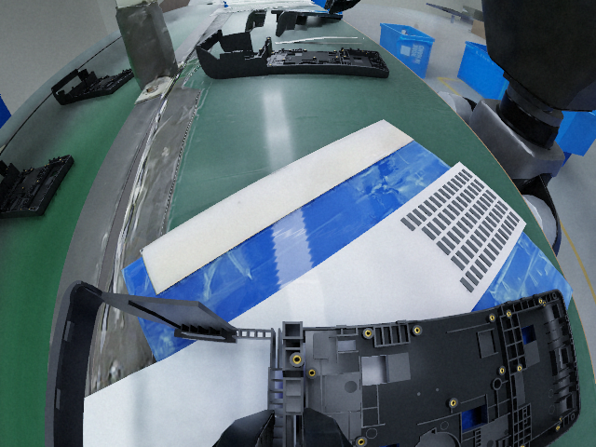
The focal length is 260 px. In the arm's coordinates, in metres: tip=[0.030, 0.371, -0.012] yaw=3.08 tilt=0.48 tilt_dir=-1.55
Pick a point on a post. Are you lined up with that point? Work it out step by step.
Post: at (147, 17)
Going straight down, the gripper lands at: (296, 398)
Gap right in the picture ≈ -0.166 m
Gap up in the picture ≈ 0.306 m
Picture right, in the arm's axes = (cos(yaw), sin(yaw)) = (cos(3.08), sin(3.08)) = (-0.998, 0.062)
Picture up, in the arm's axes = (-sin(yaw), cos(yaw)) = (-0.062, -0.998)
Move = gap right × picture right + gap up × picture up = -0.166 × (-0.998, 0.062) + 0.306 × (-0.062, -0.998) = (0.147, -0.316) m
New position = tip + move = (0.030, 0.371) + (0.147, -0.316) = (0.177, 0.055) m
Distance to move = √(0.147² + (-0.316)²) = 0.349 m
Lined up (within 0.02 m)? 0.349 ≥ 0.02, so no
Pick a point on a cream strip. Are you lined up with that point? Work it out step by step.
Cream strip: at (306, 182)
Going straight down, the gripper lands at: (296, 398)
Gap right in the picture ≈ 0.005 m
Gap up in the picture ≈ 0.112 m
Picture right, in the arm's axes = (cos(yaw), sin(yaw)) = (cos(3.08), sin(3.08)) = (-0.998, 0.062)
Picture up, in the arm's axes = (-sin(yaw), cos(yaw)) = (-0.062, -0.998)
Move = gap right × picture right + gap up × picture up = 0.005 × (-0.998, 0.062) + 0.112 × (-0.062, -0.998) = (-0.012, -0.111) m
New position = tip + move = (0.030, 0.371) + (-0.012, -0.111) = (0.018, 0.260) m
Distance to move = √((-0.012)² + (-0.111)²) = 0.112 m
Lined up (within 0.02 m)? 0.112 ≥ 0.02, so no
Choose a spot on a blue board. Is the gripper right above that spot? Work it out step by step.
Blue board: at (386, 182)
Going straight down, the gripper lands at: (296, 398)
Gap right in the picture ≈ 0.053 m
Gap up in the picture ≈ 0.112 m
Picture right, in the arm's axes = (cos(yaw), sin(yaw)) = (cos(3.08), sin(3.08)) = (-0.998, 0.062)
Picture up, in the arm's axes = (-sin(yaw), cos(yaw)) = (-0.062, -0.998)
Move = gap right × picture right + gap up × picture up = 0.053 × (-0.998, 0.062) + 0.112 × (-0.062, -0.998) = (-0.060, -0.108) m
New position = tip + move = (0.030, 0.371) + (-0.060, -0.108) = (-0.030, 0.263) m
Distance to move = √((-0.060)² + (-0.108)²) = 0.124 m
Lined up (within 0.02 m)? 0.124 ≥ 0.02, so no
